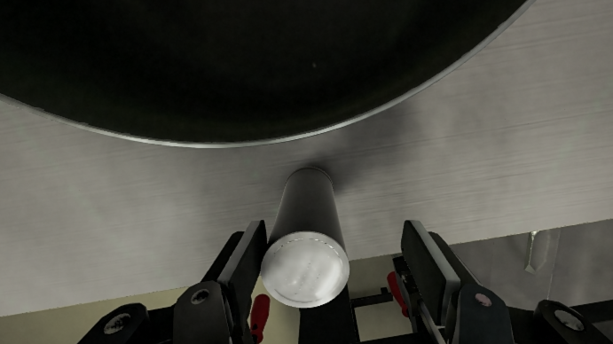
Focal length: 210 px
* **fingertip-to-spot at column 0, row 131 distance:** 26.1 centimetres.
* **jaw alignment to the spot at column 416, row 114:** Right by 6.9 centimetres, then up by 5.2 centimetres.
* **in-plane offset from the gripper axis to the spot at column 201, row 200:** Left by 11.1 centimetres, then down by 2.1 centimetres.
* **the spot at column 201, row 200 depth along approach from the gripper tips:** 6.1 centimetres.
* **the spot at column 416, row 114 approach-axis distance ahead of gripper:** 7.0 centimetres.
